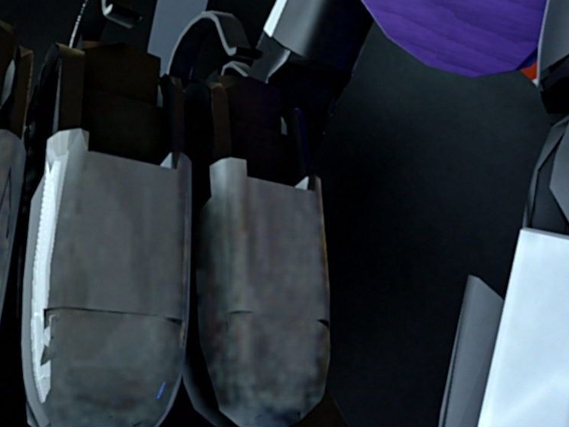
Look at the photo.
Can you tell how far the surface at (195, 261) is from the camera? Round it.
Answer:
8 centimetres
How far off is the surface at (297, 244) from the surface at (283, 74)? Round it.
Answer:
6 centimetres
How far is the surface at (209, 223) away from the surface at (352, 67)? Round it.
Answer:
6 centimetres
